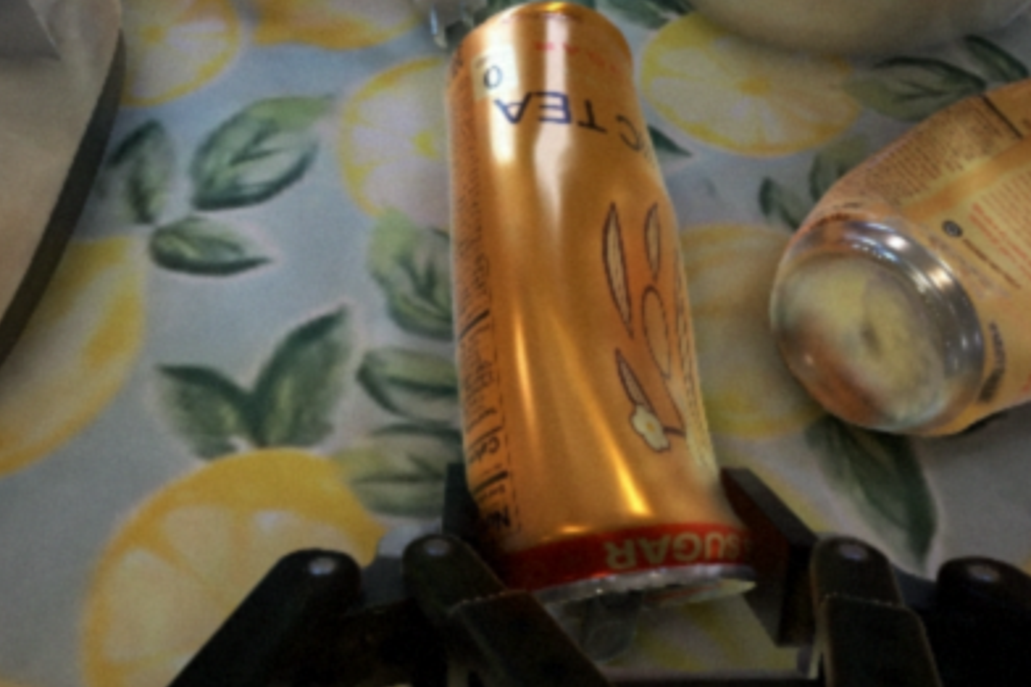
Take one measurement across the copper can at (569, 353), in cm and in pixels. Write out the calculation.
Real size ≈ 14.8 cm
Opposite edges: (486, 21), (636, 621)
Size in the image = √((636 − 486)² + (621 − 21)²) = 618 px
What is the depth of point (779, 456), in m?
0.186
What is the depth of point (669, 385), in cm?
15.2
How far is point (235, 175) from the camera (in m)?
0.227
